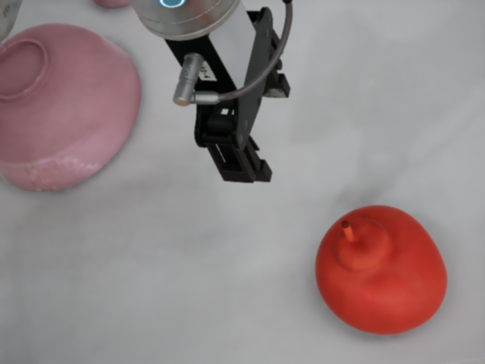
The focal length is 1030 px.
Width-wise, the red round toy at (371,284) comes in at 0.078m.
Of the red round toy at (371,284) and the pink bowl at (82,76), the more remote from the camera is the pink bowl.
